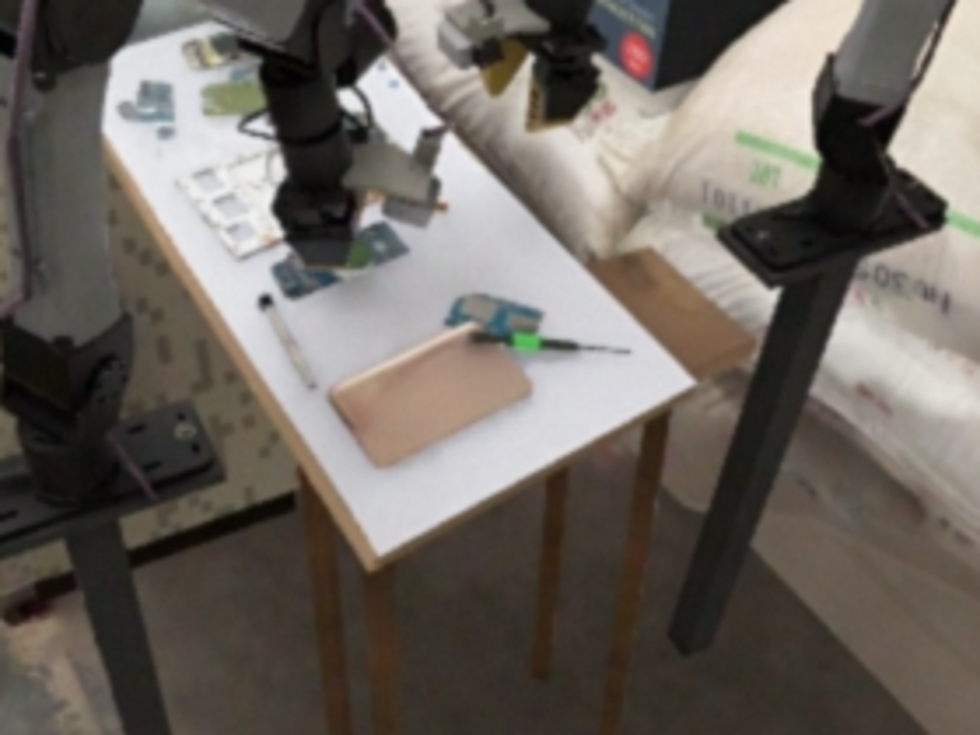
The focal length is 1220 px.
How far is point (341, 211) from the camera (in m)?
0.985
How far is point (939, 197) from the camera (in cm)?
113.0
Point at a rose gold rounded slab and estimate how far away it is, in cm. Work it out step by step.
Pixel: (425, 379)
Opposite edges: (350, 432), (507, 353)
Size in the image = sqrt((507 - 350)**2 + (432 - 353)**2) = 176 px
Actual size ~ 15.3 cm
Depth = focal length * actual size / size in the image = 1220 * 15.3 / 176 = 106.1 cm
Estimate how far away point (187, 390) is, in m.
1.591
